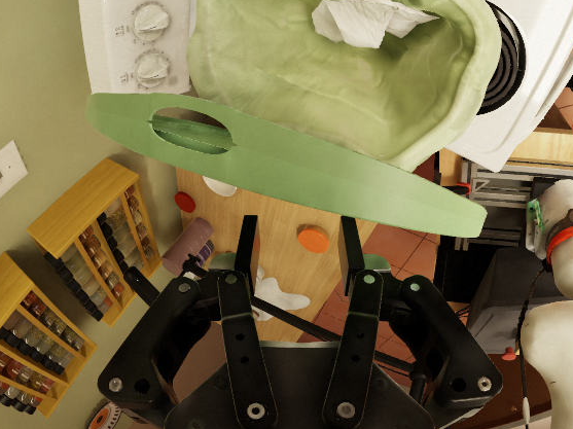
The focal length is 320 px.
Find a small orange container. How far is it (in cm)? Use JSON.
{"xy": [318, 241], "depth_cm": 75.7}
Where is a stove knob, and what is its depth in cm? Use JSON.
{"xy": [152, 19], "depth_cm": 34.9}
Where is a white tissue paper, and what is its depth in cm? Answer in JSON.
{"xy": [329, 23], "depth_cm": 36.4}
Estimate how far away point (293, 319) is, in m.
0.625
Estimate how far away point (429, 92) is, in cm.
28.2
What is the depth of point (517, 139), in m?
0.434
